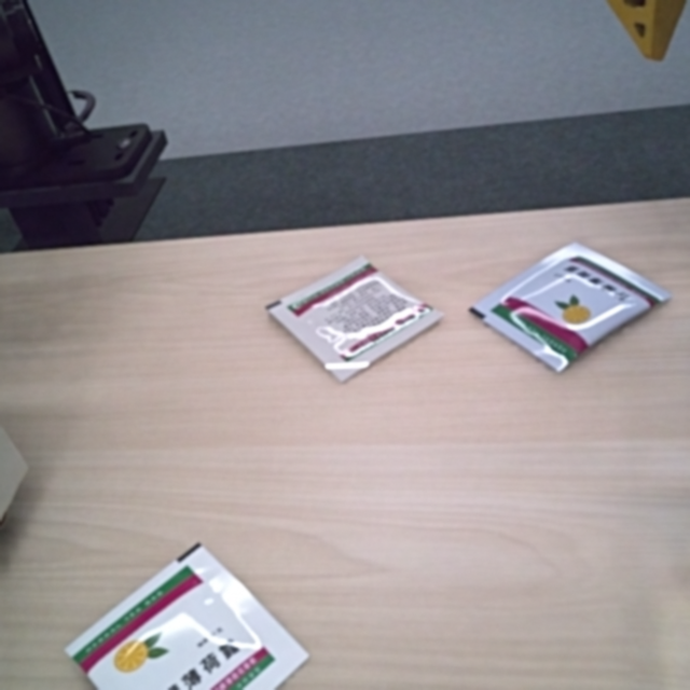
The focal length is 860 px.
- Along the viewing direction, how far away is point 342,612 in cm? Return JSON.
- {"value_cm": 34.8}
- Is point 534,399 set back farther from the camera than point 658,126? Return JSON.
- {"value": false}
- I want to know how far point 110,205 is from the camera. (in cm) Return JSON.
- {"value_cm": 201.5}
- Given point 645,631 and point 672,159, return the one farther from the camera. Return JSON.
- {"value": "point 672,159"}
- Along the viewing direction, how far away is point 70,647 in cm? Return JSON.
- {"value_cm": 35.9}
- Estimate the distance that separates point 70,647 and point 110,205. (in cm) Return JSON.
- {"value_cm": 177.2}
